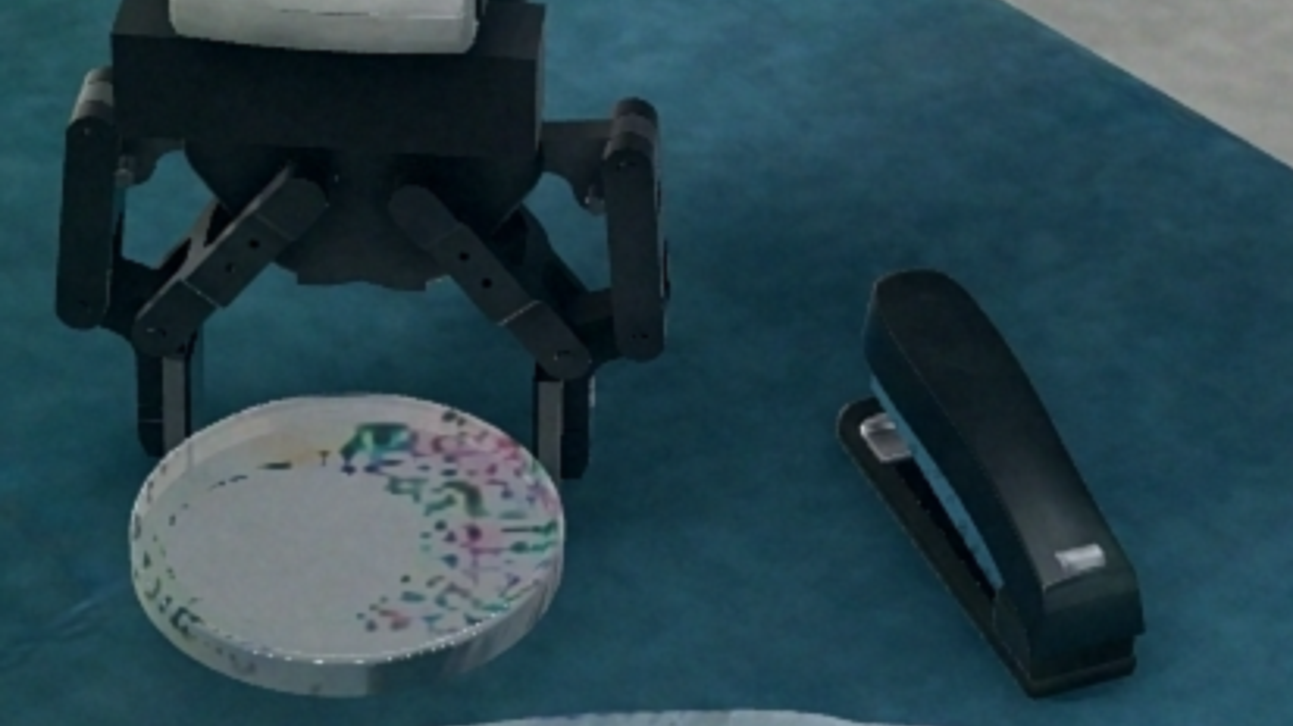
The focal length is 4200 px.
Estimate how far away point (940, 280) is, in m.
1.06
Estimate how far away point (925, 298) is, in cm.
105.5
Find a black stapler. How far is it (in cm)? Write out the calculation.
Location: (994, 430)
Endpoints: (867, 313), (1126, 676)
Size in the image = √((1126 - 867)² + (676 - 313)²) = 446 px
Real size ≈ 11.5 cm
Distance = focal length × real size / size in the image = 4200 × 11.5 / 446 = 108.3 cm
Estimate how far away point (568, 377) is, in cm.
101.4
